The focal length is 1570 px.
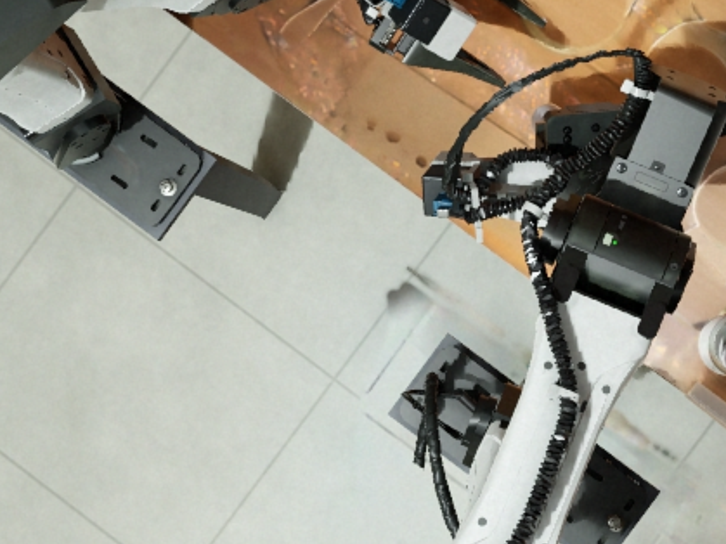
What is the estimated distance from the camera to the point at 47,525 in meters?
2.114

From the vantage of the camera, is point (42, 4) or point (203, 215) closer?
point (42, 4)

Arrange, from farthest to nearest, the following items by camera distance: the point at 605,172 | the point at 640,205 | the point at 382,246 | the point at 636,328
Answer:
the point at 382,246 → the point at 605,172 → the point at 640,205 → the point at 636,328

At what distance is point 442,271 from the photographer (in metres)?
2.065

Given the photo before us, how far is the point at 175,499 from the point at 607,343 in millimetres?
1330

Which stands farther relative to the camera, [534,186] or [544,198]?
[534,186]

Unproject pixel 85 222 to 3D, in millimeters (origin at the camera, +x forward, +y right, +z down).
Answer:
(2119, -367, -65)

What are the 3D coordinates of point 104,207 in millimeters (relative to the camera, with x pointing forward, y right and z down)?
(2117, -342, -86)

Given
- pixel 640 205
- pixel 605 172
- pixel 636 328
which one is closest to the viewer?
pixel 636 328

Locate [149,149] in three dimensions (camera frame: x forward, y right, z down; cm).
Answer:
(126.3, -16.9, -9.7)

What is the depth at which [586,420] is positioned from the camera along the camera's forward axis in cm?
83.9

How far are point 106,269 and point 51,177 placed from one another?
144 millimetres

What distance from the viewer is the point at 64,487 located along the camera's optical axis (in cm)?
211.3

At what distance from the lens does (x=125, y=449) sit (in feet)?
6.906

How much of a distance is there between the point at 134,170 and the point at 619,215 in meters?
0.510

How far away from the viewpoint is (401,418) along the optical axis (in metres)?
1.245

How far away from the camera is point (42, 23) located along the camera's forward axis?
873mm

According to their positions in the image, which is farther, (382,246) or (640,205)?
(382,246)

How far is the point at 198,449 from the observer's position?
209.4cm

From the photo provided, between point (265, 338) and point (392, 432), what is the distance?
0.682 ft

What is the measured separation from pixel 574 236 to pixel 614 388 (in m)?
0.088

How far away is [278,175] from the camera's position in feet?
6.866

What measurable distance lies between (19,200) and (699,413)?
942 millimetres
